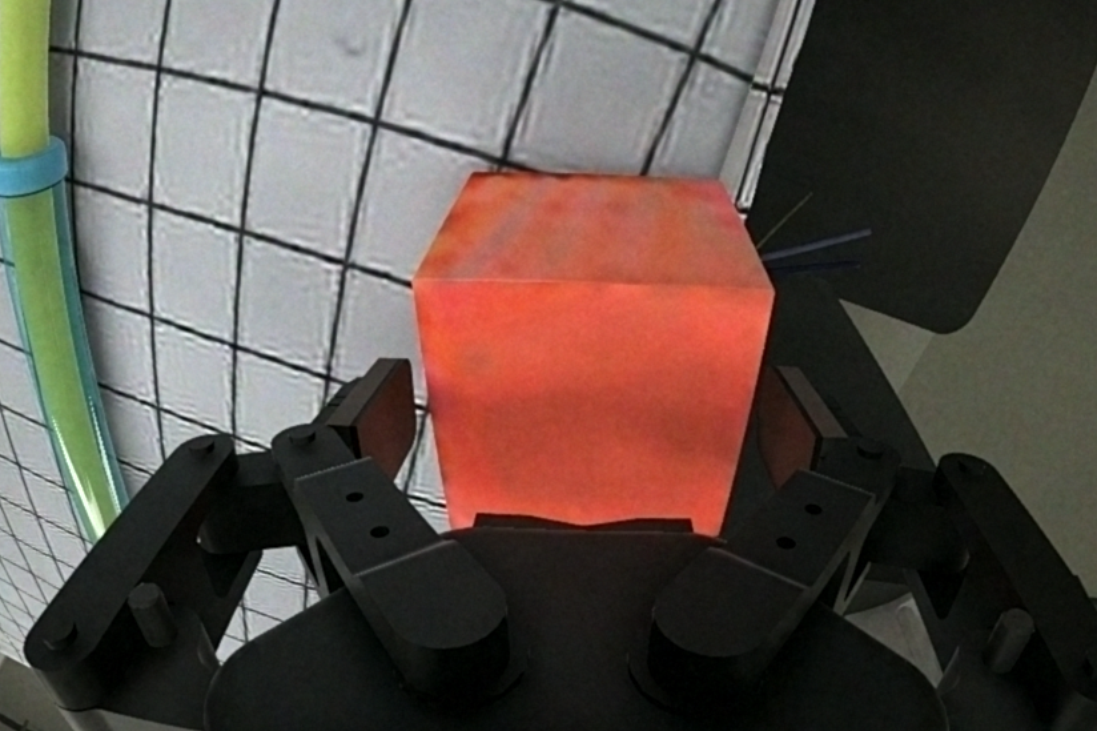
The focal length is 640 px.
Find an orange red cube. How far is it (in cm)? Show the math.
Location: (610, 277)
Edges: (421, 348), (761, 357)
Size in pixels = sqrt((761 - 421)^2 + (357 - 348)^2) = 340 px
Physical size ≈ 6.8 cm
Depth = focal length * physical size / size in pixels = 640 * 6.8 / 340 = 12.8 cm
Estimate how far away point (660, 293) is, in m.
0.116
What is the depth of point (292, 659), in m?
0.060
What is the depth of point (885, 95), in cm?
64.6
